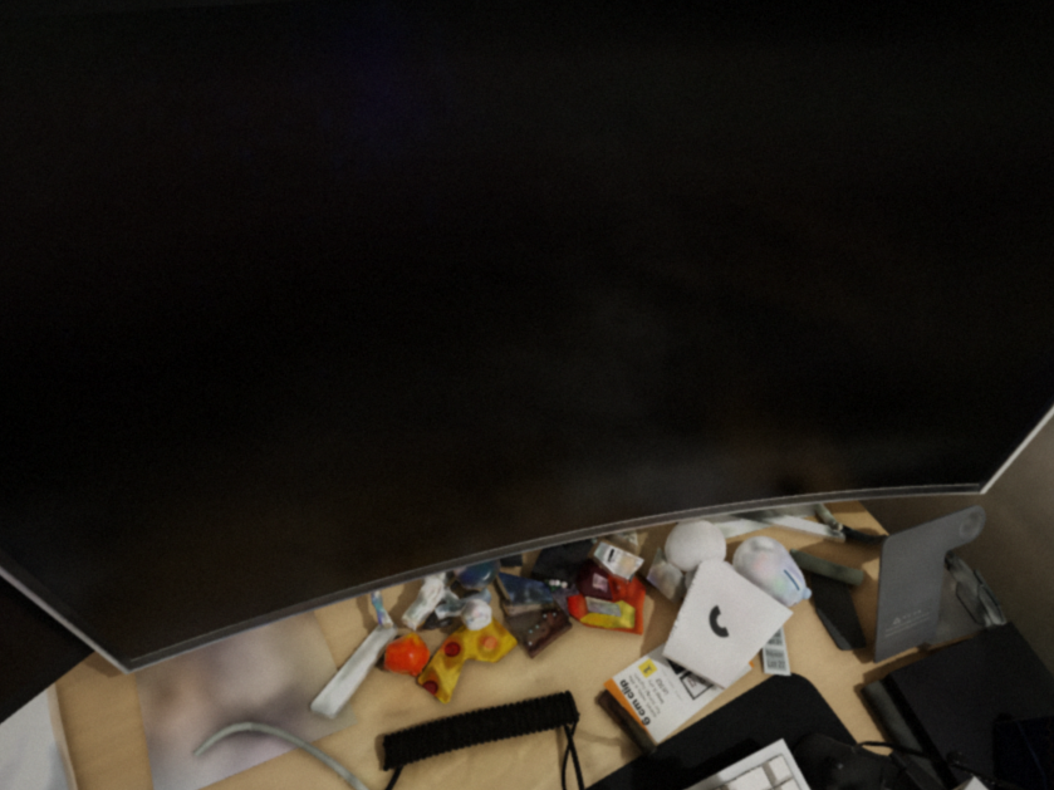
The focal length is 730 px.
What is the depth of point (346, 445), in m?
0.427
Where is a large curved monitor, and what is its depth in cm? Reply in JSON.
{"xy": [240, 279], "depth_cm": 32.1}
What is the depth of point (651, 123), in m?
0.327
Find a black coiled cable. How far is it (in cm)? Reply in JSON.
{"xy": [412, 744], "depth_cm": 57.0}
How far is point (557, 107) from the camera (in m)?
0.308
